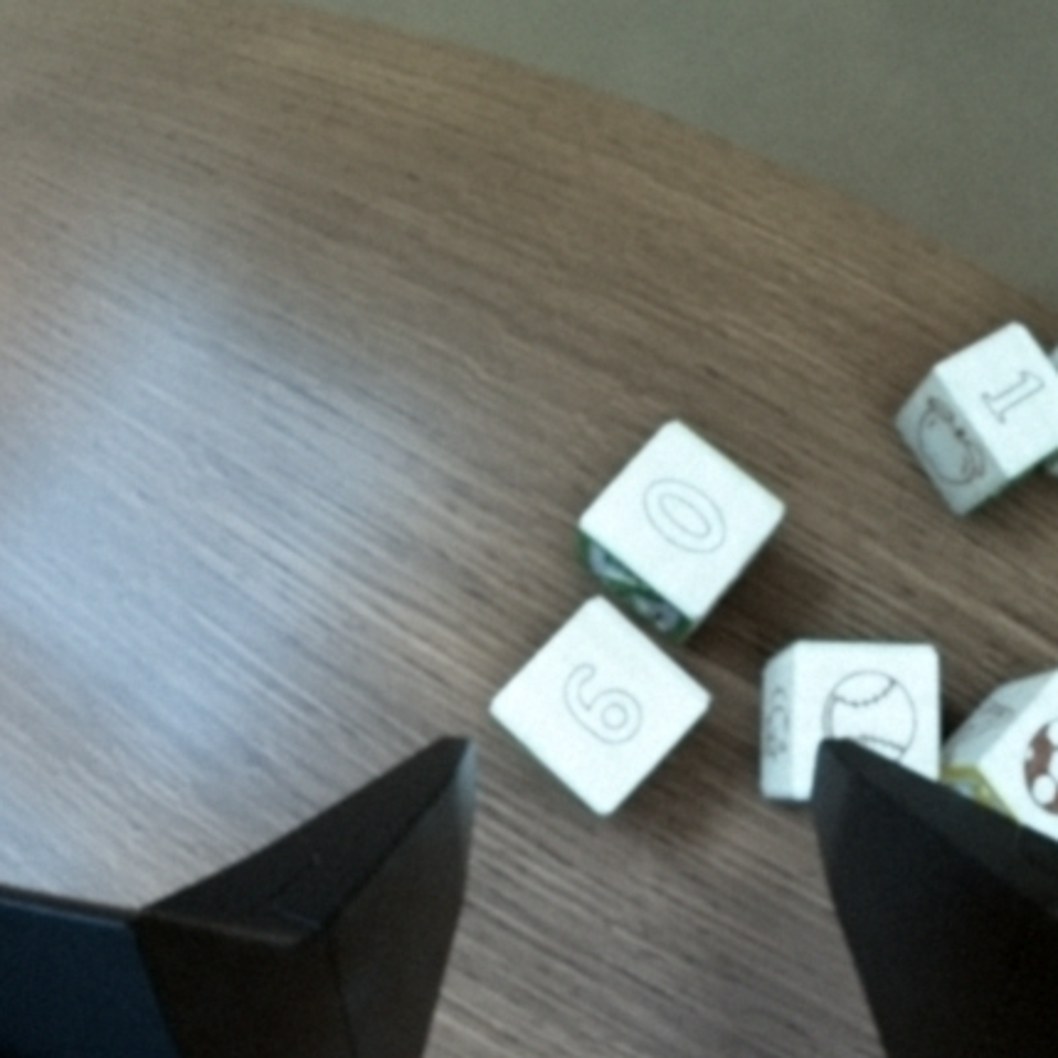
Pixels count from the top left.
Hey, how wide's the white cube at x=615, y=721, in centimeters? 2.9 centimeters
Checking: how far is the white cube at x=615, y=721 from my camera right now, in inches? 5.9 inches
